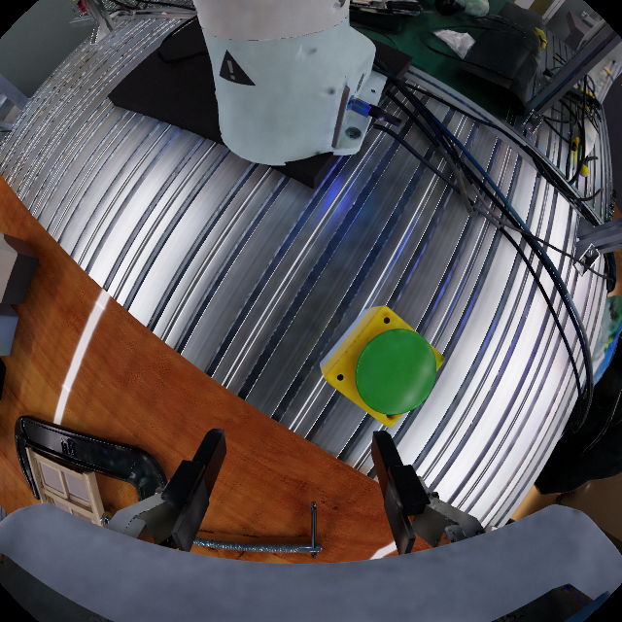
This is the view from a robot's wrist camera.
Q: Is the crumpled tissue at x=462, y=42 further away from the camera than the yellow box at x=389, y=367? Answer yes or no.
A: Yes.
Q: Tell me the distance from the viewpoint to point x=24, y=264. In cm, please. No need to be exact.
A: 24 cm.
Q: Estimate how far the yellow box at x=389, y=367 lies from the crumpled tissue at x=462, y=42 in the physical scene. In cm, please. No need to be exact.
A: 63 cm.
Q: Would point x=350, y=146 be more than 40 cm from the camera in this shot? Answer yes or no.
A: No.
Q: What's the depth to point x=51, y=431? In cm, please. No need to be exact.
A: 24 cm.
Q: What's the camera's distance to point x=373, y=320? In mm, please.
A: 204 mm.
